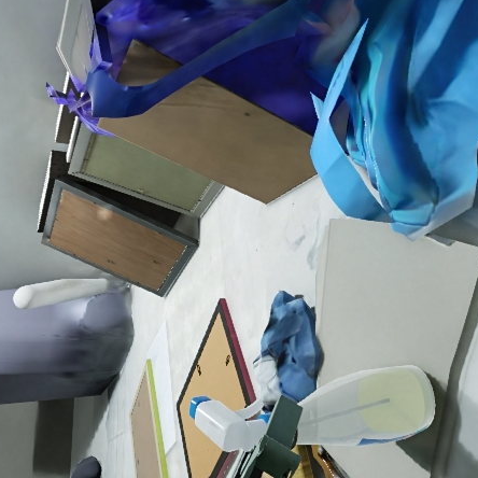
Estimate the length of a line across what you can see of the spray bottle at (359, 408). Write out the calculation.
Physical size ≈ 7.1 cm
Edge pixels: (356, 372), (364, 445)
Apparent size = √((364 - 356)² + (445 - 372)²) = 73 px
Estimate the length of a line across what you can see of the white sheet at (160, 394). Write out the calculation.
Physical size ≈ 30.5 cm
Edge pixels: (156, 337), (166, 453)
Apparent size = √((166 - 156)² + (453 - 337)²) = 116 px
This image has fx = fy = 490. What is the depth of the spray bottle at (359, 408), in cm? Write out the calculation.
Depth = focal length × physical size / apparent size = 490 × 7.1 / 73 = 47.7 cm
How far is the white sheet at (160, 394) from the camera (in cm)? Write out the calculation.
Depth = focal length × physical size / apparent size = 490 × 30.5 / 116 = 128.8 cm
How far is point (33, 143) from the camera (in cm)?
113.8
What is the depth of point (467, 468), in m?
0.457
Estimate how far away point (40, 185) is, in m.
1.261
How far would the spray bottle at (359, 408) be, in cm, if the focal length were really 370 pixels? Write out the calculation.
Depth = focal length × physical size / apparent size = 370 × 7.1 / 73 = 36.0 cm
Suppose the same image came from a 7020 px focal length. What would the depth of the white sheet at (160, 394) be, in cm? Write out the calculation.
Depth = focal length × physical size / apparent size = 7020 × 30.5 / 116 = 1845.8 cm
